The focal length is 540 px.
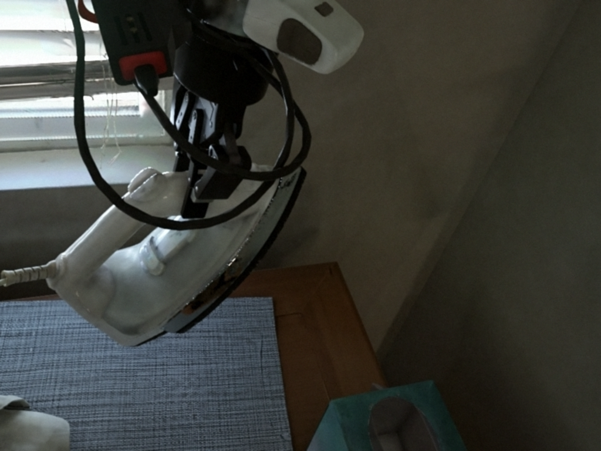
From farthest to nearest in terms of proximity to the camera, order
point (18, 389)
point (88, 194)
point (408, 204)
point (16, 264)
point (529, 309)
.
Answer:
1. point (408, 204)
2. point (529, 309)
3. point (16, 264)
4. point (88, 194)
5. point (18, 389)

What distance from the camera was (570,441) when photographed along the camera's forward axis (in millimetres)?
764

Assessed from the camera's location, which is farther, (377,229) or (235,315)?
(377,229)

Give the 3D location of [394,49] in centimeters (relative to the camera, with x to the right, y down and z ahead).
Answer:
(11.5, -21.5, 66.0)

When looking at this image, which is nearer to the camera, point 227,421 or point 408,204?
point 227,421

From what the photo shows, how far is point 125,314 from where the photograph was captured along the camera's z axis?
1.703 feet

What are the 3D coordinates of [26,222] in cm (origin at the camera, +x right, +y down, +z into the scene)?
(-35.5, -0.4, 70.1)

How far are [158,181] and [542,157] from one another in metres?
0.561

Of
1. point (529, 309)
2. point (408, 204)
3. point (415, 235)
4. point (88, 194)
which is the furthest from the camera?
point (415, 235)

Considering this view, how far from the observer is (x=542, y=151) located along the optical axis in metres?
0.769

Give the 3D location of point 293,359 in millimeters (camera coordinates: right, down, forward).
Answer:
(-9, 171, 692)

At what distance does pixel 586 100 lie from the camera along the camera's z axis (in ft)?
2.264

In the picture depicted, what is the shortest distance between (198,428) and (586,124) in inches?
23.83

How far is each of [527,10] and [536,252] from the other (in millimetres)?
337

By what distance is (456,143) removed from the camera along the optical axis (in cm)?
81.7

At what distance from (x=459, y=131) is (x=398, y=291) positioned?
40.4 centimetres

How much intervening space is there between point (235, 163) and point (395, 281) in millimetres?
719

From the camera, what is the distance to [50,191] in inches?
26.59

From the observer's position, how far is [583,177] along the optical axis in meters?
0.705

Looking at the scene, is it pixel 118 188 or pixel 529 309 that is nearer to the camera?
pixel 118 188

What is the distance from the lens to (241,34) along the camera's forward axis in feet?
1.163

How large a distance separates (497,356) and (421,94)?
0.463 m

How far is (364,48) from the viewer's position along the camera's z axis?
64.7 centimetres
